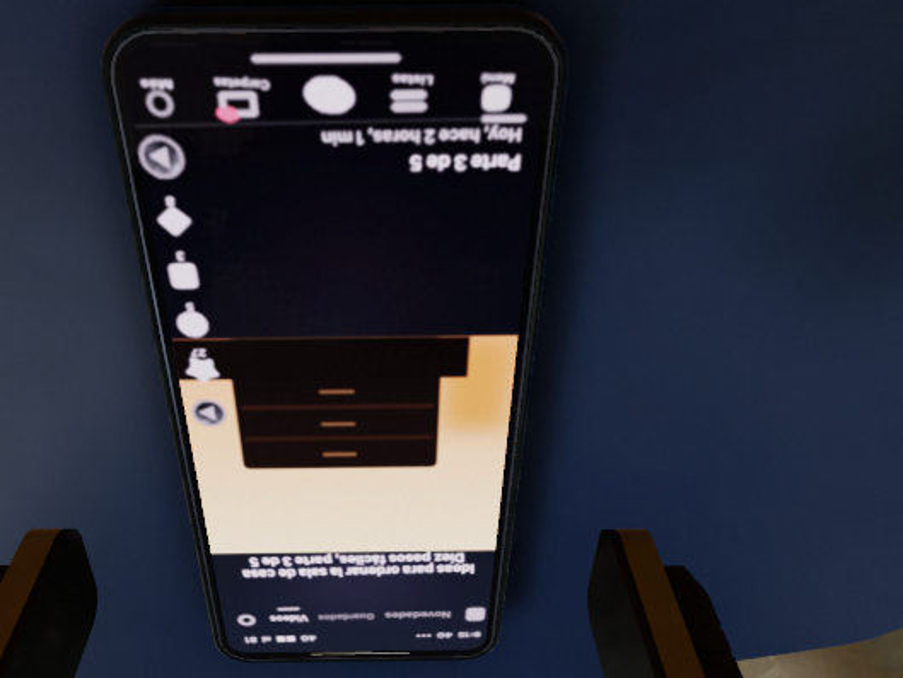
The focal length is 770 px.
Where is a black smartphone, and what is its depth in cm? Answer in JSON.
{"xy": [304, 431], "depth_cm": 16.4}
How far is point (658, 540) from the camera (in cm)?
19.9
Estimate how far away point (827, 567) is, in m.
0.206
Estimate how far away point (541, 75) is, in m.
0.124
